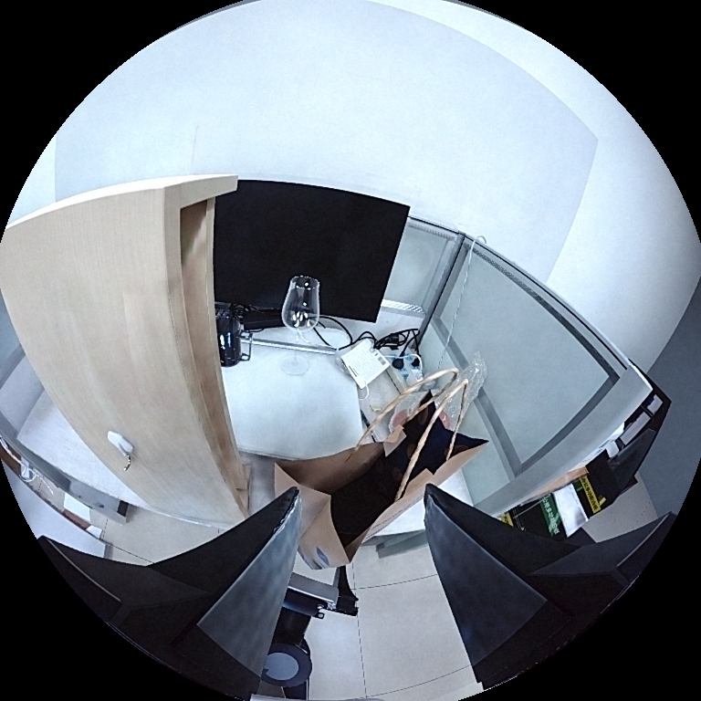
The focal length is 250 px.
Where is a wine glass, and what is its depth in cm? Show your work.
Pixel: (307, 298)
Edges: (284, 324), (314, 325)
Apparent span = √((314 − 284)² + (325 − 324)²) = 30 px
Actual span ≈ 6.2 cm
Distance from the camera = focal length × actual span ÷ apparent span = 250 × 6.2 ÷ 30 = 51.7 cm
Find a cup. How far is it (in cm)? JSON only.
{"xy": [231, 345], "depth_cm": 51.8}
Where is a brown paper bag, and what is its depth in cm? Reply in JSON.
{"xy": [396, 473], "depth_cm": 37.8}
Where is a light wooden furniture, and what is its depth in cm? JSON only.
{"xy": [77, 317], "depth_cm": 8.7}
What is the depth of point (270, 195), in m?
0.46
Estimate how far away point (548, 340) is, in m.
0.36
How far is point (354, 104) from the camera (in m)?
0.42
